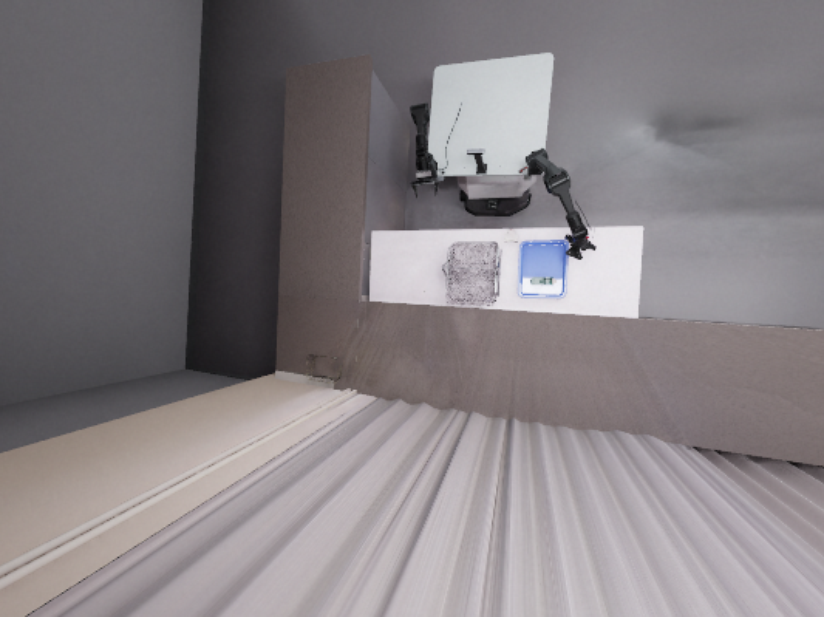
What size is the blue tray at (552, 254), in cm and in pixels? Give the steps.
Real span ≈ 32.5 cm
Edge pixels: (543, 239), (543, 298)
Apparent span = 298 − 239 = 59 px
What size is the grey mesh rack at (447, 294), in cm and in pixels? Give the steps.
Real span ≈ 30.6 cm
Edge pixels: (445, 273), (500, 273)
Apparent span = 500 − 445 = 55 px
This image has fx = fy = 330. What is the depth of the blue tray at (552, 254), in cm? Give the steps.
Depth = focal length × real span / apparent span = 330 × 32.5 / 59 = 181.8 cm
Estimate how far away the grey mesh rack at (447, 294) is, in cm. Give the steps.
Depth = focal length × real span / apparent span = 330 × 30.6 / 55 = 183.6 cm
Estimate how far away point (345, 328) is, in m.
2.08
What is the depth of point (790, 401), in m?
1.46
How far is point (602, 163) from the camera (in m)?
2.41
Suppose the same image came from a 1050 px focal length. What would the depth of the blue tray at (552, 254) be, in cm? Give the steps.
Depth = focal length × real span / apparent span = 1050 × 32.5 / 59 = 578.4 cm
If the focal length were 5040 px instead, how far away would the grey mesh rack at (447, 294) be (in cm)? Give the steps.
Depth = focal length × real span / apparent span = 5040 × 30.6 / 55 = 2804.1 cm
